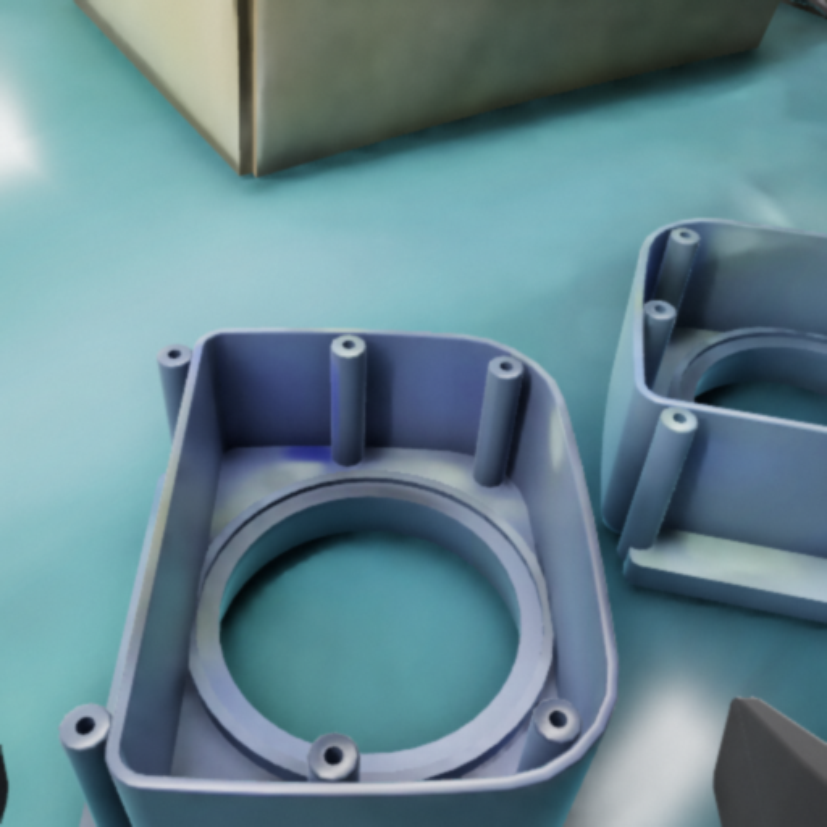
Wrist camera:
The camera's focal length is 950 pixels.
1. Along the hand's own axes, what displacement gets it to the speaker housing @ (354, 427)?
0 cm to the left / 1 cm up / 6 cm forward
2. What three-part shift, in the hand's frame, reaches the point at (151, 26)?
7 cm to the left / 7 cm up / 22 cm forward
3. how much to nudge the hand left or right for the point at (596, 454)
4 cm to the right
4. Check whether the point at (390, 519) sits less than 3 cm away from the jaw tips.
no
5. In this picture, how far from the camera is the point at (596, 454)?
about 19 cm
